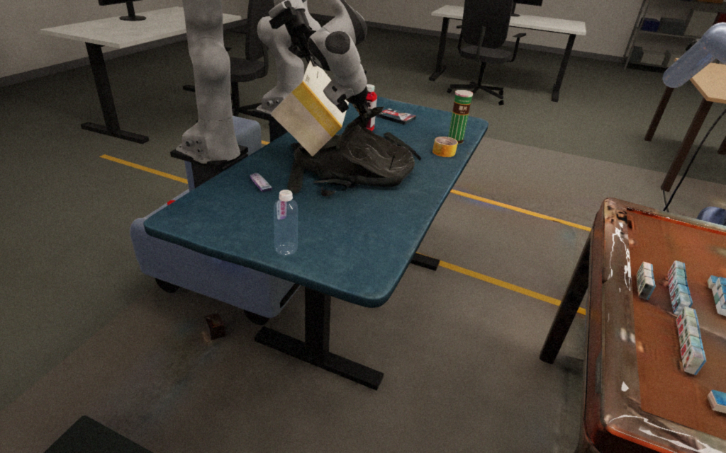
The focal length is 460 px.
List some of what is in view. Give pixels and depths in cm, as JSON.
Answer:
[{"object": "mahjong tile", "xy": [693, 356], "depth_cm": 93.2}, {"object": "dark backpack", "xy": [369, 156], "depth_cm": 155.2}, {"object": "clear water bottle", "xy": [282, 215], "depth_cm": 111.1}, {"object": "booklet", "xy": [306, 122], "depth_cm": 151.4}, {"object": "green cylindrical can", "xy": [462, 102], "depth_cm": 178.4}]

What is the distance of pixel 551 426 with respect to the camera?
1702mm

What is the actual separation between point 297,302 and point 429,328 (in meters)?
0.62

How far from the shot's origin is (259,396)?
172.8cm

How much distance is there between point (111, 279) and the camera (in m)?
2.21

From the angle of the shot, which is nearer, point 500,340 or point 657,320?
point 657,320

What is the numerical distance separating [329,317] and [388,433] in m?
0.46

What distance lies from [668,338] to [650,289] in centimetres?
13.2

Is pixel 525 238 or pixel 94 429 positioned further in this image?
pixel 525 238

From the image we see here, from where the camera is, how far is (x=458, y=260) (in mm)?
2525

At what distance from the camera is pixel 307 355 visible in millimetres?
1856

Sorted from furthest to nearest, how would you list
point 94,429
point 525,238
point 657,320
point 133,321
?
point 525,238
point 133,321
point 94,429
point 657,320

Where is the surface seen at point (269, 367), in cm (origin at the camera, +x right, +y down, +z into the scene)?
(-37.5, 56.2, 184.2)

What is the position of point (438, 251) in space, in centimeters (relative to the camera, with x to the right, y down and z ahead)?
(42.3, 14.1, 257.9)

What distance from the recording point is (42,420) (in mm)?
1591

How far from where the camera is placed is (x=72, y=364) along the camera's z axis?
178.8cm

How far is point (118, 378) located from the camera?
1751 millimetres

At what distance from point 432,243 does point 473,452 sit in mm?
1254
